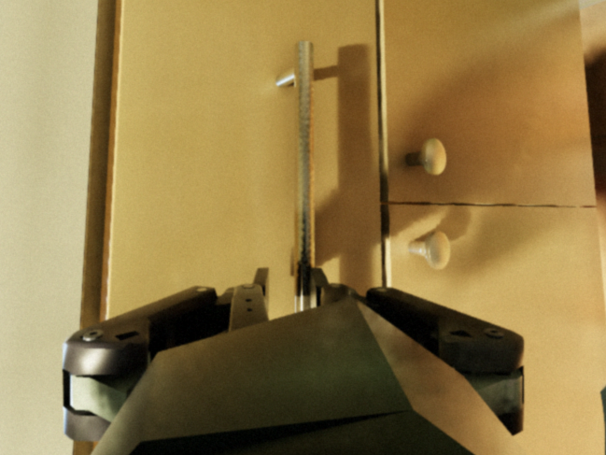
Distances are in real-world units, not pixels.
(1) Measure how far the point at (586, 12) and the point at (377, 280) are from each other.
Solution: Approx. 826mm.
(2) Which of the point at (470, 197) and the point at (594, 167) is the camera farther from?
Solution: The point at (594, 167).
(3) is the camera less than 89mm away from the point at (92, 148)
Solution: Nope.
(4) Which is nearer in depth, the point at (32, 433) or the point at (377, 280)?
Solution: The point at (32, 433).
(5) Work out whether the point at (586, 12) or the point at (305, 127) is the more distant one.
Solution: The point at (586, 12).
